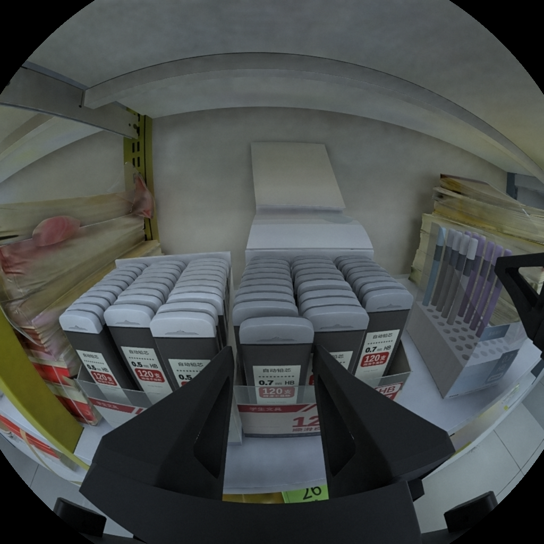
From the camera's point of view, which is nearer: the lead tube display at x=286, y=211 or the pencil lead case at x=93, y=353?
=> The pencil lead case
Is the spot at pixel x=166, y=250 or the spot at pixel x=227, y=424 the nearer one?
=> The spot at pixel x=227, y=424
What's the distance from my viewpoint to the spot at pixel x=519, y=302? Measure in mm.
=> Roughly 96 mm
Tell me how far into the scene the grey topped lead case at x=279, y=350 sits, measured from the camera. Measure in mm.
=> Roughly 98 mm
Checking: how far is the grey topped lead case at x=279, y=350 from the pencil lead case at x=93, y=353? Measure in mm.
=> Roughly 113 mm
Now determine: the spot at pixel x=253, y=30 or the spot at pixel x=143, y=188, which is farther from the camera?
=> The spot at pixel x=143, y=188
